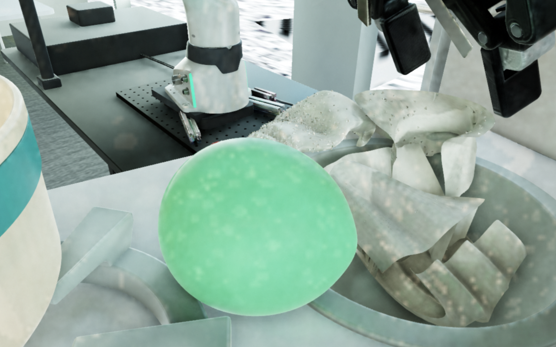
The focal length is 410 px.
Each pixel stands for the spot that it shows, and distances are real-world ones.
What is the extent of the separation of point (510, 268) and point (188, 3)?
2.543 ft

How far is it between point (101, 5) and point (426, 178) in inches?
57.34

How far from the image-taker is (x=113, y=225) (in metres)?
0.162

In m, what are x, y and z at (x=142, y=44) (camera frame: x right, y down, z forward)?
(-0.443, -0.422, 1.359)

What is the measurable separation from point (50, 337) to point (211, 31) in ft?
2.535

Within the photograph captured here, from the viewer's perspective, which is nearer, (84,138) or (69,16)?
(84,138)

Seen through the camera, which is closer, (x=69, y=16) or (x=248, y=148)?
(x=248, y=148)

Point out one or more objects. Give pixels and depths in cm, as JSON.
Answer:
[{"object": "small dark box", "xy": [103, 14], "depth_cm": 138.6}, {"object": "crumpled beige-grey towel", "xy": [411, 227], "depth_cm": 21.9}]

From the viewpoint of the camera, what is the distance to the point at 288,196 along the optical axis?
126 millimetres

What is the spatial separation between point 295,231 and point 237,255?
19mm

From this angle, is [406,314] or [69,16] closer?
[406,314]

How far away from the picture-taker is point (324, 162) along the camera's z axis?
0.268 metres

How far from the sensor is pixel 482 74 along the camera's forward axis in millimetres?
297

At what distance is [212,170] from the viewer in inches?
5.17

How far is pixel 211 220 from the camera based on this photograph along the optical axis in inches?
4.89

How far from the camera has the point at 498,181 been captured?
9.71 inches

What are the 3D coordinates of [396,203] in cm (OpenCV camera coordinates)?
(6.5, 1.6, 22.6)

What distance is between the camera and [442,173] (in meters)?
0.272
